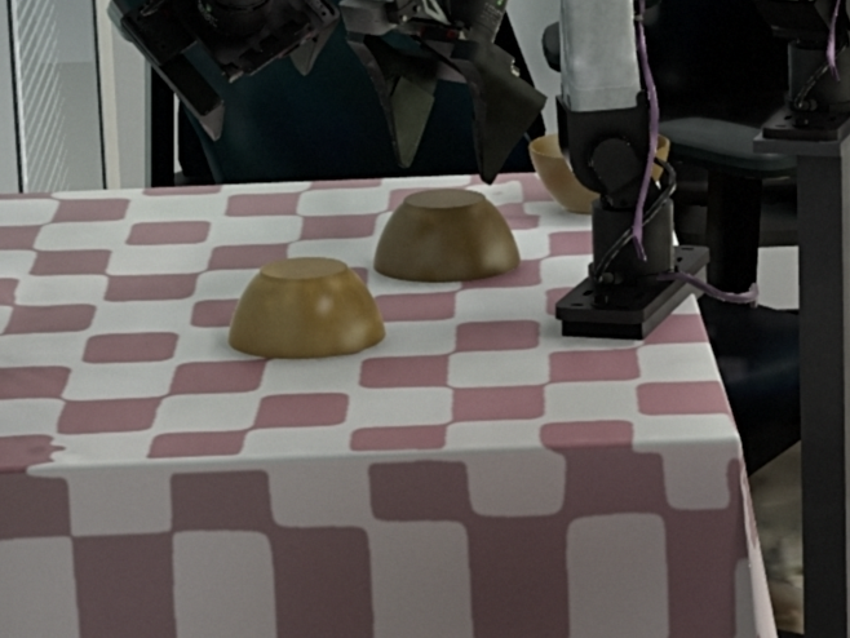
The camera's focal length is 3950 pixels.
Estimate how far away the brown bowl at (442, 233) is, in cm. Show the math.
True size ~ 10.7 cm
Opposite edges: (379, 235), (513, 235)
Apparent size = 513 - 379 = 134 px
Depth = focal length * true size / apparent size = 3950 * 10.7 / 134 = 315.4 cm
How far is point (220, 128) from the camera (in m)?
3.055
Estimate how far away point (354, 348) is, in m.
2.926
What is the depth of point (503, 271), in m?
3.136
